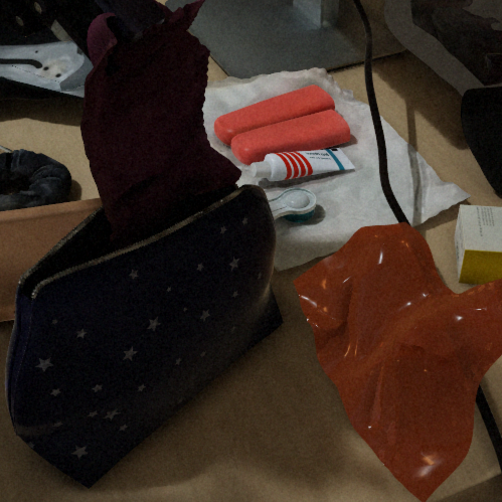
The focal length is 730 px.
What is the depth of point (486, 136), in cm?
62.6
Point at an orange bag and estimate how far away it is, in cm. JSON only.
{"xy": [362, 294], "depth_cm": 45.2}
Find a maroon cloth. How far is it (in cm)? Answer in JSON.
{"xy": [169, 159], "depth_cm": 39.0}
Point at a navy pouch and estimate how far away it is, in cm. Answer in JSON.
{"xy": [135, 345], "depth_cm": 38.5}
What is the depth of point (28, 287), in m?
0.374
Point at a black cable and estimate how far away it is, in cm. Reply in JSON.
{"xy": [384, 176], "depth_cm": 53.3}
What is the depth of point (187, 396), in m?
0.446
